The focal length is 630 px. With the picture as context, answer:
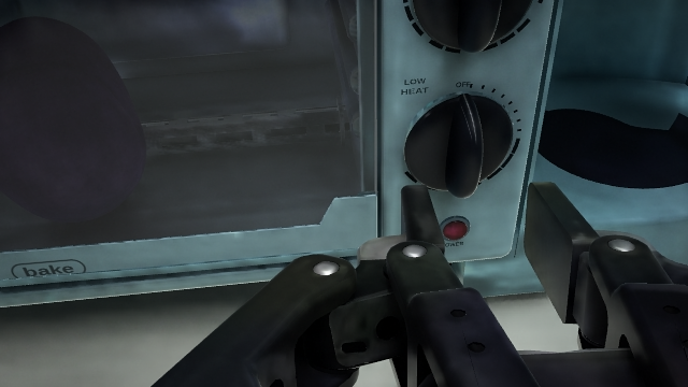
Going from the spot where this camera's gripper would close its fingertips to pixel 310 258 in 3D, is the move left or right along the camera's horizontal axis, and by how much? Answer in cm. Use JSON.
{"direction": "left", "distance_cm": 4.3}

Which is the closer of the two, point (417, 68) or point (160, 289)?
point (417, 68)

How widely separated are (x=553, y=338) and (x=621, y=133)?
0.352ft

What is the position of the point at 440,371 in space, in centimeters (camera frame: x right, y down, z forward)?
(1.4, 2.5, 8.9)

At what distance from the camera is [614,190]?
0.267 m

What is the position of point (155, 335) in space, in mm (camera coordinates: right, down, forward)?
(-81, 61, 270)

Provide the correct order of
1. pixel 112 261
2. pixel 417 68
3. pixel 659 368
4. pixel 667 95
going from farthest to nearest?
1. pixel 667 95
2. pixel 112 261
3. pixel 417 68
4. pixel 659 368

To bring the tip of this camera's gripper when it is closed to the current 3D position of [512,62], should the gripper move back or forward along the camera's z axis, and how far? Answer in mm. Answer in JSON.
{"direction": "forward", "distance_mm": 29}

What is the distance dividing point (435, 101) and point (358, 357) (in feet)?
0.351

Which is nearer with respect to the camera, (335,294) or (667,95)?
(335,294)

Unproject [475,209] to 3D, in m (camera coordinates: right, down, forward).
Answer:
(0.050, 0.006, 0.238)

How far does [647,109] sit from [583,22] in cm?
5.6

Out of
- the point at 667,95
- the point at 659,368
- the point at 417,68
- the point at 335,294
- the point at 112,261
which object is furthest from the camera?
the point at 667,95

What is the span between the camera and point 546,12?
7.62 inches

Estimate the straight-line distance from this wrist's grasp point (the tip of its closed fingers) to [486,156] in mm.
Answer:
49

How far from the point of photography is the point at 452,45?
0.632 feet

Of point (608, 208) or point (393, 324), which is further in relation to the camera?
point (608, 208)

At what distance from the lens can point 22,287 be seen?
0.243 m

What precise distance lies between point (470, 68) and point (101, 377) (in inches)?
7.36

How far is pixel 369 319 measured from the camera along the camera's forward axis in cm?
12.3

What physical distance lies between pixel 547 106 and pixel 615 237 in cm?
20.4

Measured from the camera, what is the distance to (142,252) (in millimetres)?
235

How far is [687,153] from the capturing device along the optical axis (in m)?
0.285

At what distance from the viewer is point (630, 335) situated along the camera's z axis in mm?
99

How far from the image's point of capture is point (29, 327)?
0.906 ft

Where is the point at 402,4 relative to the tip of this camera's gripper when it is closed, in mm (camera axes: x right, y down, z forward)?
(-19, -62, 13)

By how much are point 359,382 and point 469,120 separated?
0.113 meters
